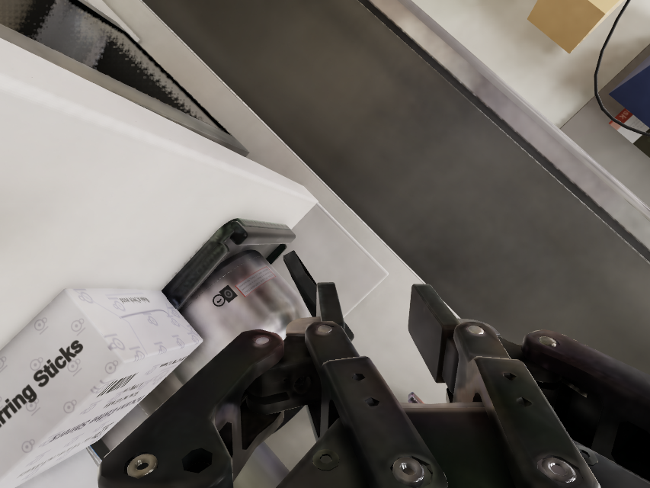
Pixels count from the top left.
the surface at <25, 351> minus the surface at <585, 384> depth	5.9 in
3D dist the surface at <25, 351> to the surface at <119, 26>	20.2 in
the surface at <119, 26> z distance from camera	23.1 in
